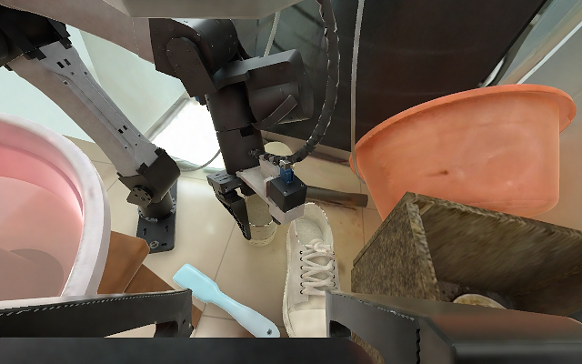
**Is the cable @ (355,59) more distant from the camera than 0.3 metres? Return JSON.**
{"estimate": true}

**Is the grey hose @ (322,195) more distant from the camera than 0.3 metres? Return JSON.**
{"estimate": true}

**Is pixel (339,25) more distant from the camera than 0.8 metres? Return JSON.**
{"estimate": false}

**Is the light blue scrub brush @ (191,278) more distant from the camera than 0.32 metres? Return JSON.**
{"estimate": true}

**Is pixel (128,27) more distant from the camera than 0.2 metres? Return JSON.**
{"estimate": true}

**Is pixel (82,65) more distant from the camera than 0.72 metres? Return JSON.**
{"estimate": false}

